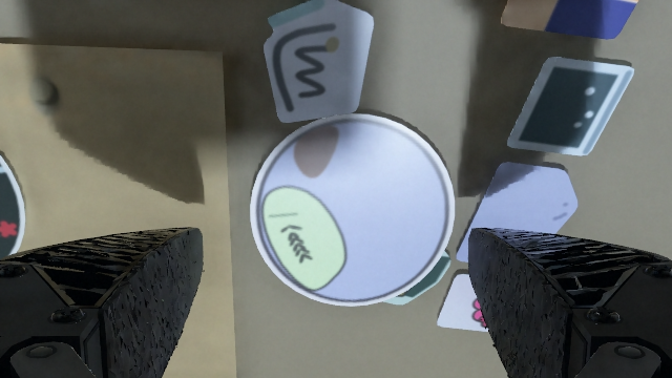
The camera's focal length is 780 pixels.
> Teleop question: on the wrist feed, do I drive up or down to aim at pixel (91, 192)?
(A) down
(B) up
(B) up
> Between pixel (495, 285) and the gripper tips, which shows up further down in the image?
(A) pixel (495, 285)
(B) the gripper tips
(A) pixel (495, 285)
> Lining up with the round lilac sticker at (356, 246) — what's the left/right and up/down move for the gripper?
Right 0.005 meters and down 0.005 meters
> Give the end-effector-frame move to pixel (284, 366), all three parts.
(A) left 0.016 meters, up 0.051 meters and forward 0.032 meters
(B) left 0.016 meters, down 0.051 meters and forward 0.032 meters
(B) left 0.016 meters, down 0.051 meters and forward 0.032 meters
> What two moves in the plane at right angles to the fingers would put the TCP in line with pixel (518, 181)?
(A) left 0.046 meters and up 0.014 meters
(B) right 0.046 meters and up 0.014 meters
(B) right 0.046 meters and up 0.014 meters
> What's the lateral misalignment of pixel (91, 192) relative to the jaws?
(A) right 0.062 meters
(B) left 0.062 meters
(B) left 0.062 meters
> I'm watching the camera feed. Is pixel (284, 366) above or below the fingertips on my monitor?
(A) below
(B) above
(A) below
